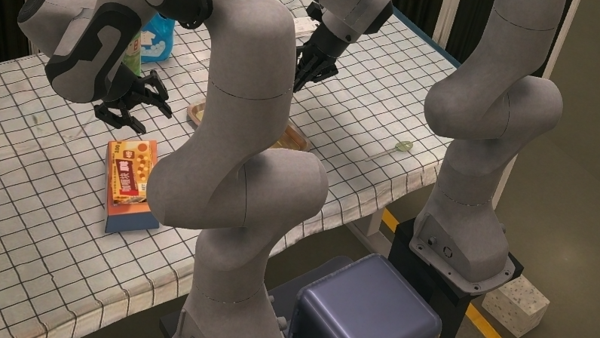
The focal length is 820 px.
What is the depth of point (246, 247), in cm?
118.6
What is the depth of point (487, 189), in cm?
150.0
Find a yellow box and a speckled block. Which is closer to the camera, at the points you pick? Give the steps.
Yellow box: at (130, 176), depth ≈ 152.7 cm
Speckled block: at (518, 296), depth ≈ 238.9 cm
Depths: 152.7 < 238.9
Closer to the camera: yellow box
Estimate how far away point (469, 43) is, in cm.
249.2
